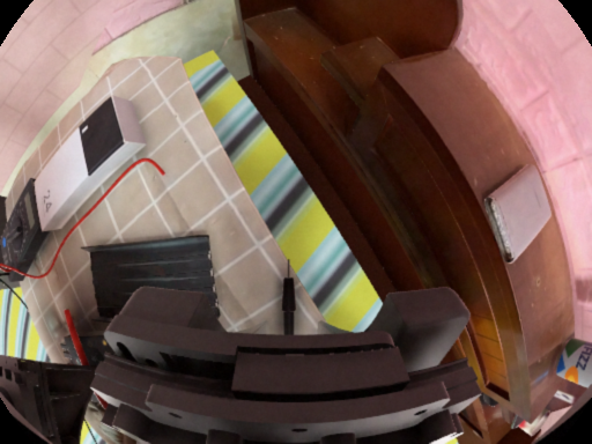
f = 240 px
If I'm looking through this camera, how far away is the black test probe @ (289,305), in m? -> 0.151 m.
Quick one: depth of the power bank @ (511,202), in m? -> 0.146 m.
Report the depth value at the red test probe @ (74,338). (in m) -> 0.122 m.
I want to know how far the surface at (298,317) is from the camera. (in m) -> 0.161 m.
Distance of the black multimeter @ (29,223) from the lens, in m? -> 0.134 m.
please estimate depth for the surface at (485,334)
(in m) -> 0.255 m.
